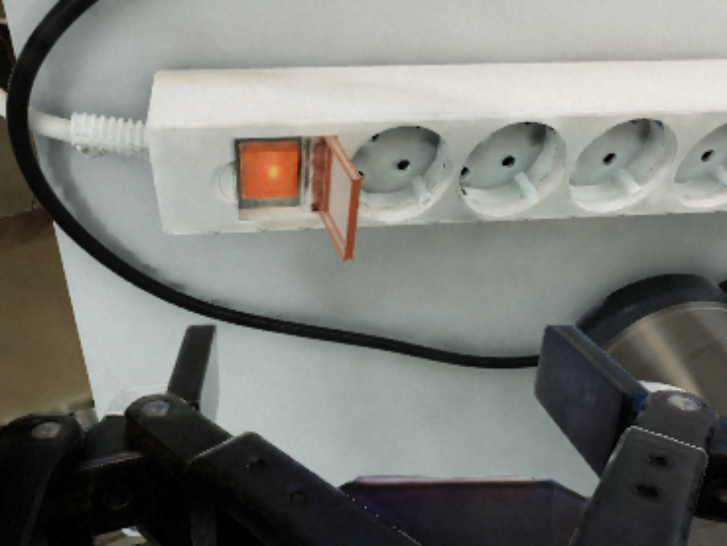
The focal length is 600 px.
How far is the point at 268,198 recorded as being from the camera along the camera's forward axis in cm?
22.1

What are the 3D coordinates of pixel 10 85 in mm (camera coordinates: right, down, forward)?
(-118, -63, 190)

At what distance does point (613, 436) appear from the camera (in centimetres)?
13.2

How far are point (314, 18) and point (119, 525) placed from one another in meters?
0.178

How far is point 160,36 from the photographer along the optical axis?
8.19 inches

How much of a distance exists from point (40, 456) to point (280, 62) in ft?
0.564

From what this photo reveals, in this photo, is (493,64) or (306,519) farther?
(493,64)

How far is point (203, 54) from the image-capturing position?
0.215 metres

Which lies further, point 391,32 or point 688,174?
point 688,174

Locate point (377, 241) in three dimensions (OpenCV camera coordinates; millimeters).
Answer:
(5, -15, 291)

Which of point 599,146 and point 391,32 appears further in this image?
point 599,146

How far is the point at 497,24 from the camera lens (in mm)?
232

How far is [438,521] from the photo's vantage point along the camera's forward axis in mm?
89

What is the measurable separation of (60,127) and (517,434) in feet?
1.168

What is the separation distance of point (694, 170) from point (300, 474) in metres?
0.241

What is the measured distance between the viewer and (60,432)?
9.7 centimetres

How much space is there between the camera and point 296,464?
8.8cm
